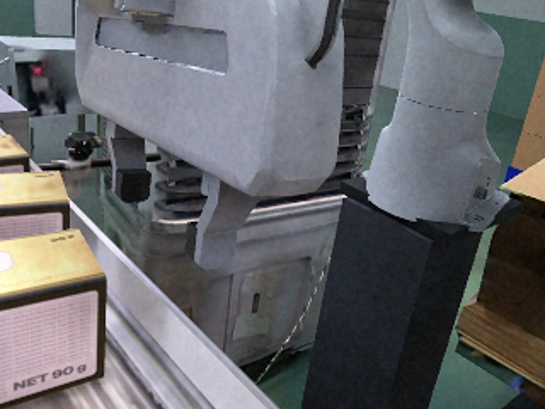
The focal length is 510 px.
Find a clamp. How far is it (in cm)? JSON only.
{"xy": [82, 164], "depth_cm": 61.3}
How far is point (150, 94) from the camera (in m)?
0.23
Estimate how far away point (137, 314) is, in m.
0.38
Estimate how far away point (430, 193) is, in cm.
62.2
